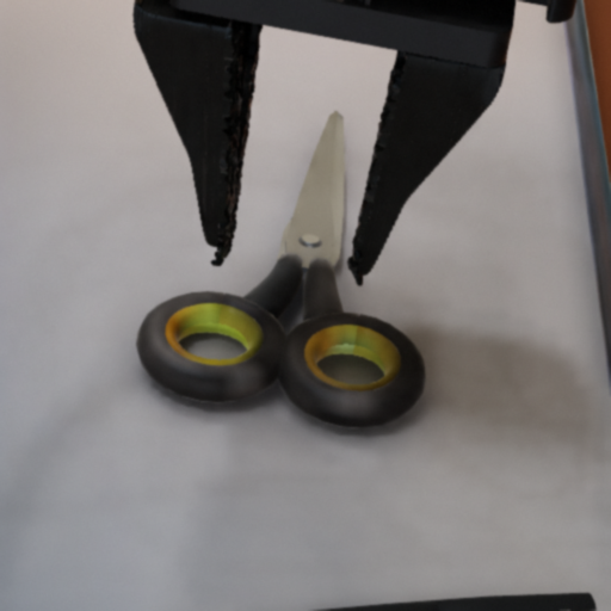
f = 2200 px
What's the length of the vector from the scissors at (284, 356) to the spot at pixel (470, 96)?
10.2 cm
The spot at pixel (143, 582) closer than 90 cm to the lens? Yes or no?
yes
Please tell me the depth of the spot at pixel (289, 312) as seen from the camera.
56.6 cm
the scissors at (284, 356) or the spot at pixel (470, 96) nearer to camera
the spot at pixel (470, 96)
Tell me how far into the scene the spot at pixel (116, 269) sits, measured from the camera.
57.3 cm
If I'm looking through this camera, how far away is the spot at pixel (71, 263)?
57.3 cm
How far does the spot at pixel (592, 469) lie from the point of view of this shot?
52.4 cm
